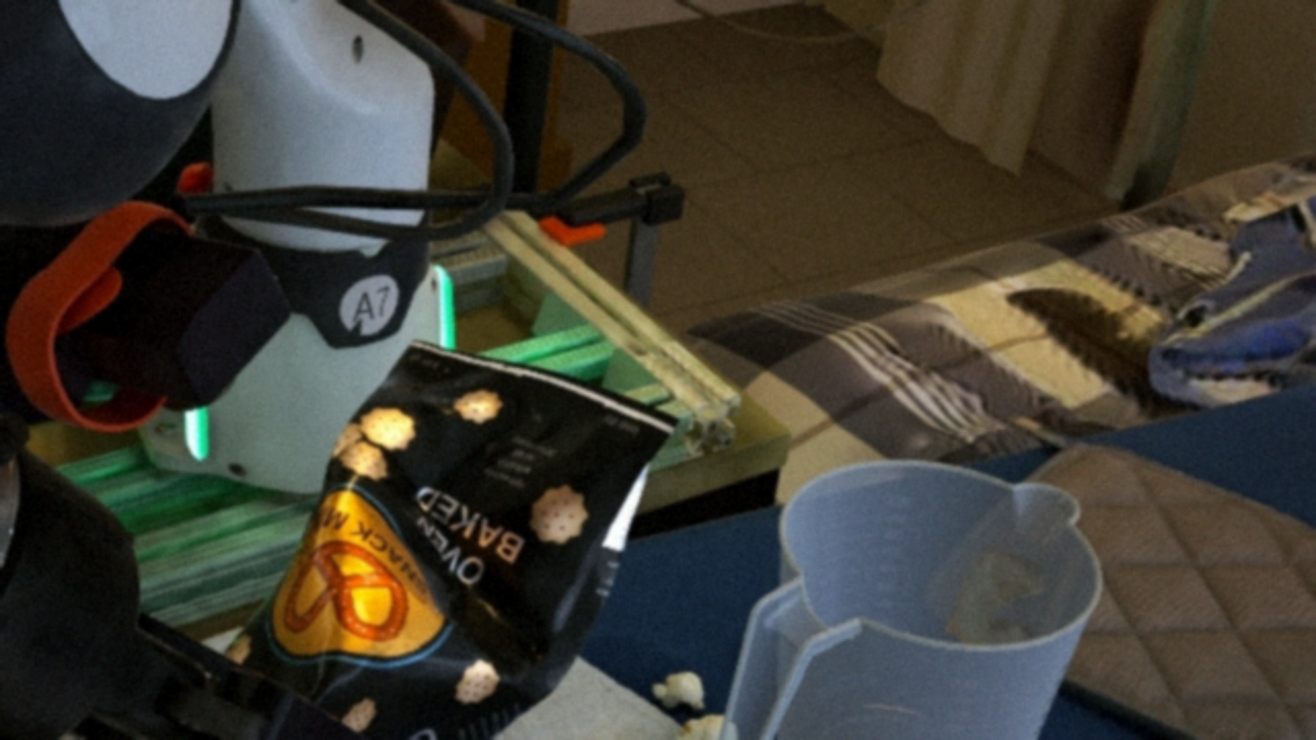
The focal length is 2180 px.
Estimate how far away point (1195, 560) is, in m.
1.111
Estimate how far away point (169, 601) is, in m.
1.126
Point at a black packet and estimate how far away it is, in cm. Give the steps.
Location: (502, 599)
Edges: (324, 472), (597, 618)
Size in the image = sqrt((597 - 324)**2 + (618 - 472)**2) = 310 px
Physical size ~ 9.7 cm
Depth = focal length * physical size / size in the image = 2180 * 9.7 / 310 = 68.2 cm
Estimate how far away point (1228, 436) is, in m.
1.242
